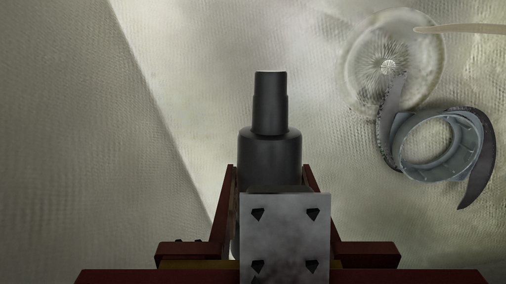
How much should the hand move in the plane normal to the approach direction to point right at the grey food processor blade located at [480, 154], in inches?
Right 7.1 in; down 0.5 in.
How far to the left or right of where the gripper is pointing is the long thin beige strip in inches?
Right 4.3 in.
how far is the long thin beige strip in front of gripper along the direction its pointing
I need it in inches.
1.0 in.
